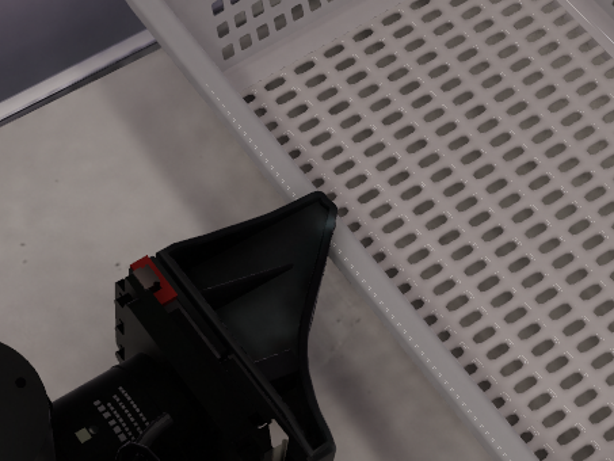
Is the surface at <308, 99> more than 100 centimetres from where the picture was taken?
No
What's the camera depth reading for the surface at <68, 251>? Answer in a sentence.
From where the picture was taken, the surface at <68, 251> is about 76.7 centimetres away.
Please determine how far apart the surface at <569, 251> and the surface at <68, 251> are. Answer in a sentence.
The distance separating the surface at <569, 251> and the surface at <68, 251> is roughly 23.8 centimetres.
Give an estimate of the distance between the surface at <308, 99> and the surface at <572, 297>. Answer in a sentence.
As the crow flies, the surface at <308, 99> to the surface at <572, 297> is 16.4 centimetres.
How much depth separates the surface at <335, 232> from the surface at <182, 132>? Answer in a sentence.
Taking the surface at <335, 232> as the reference, the surface at <182, 132> is farther away by 16.5 centimetres.
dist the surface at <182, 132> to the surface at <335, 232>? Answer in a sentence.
The straight-line distance between the surface at <182, 132> and the surface at <335, 232> is 18.7 centimetres.
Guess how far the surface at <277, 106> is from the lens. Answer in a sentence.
The range from the camera to the surface at <277, 106> is 79.4 centimetres.
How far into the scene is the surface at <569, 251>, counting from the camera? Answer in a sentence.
The surface at <569, 251> appears at a camera distance of 75.5 centimetres.
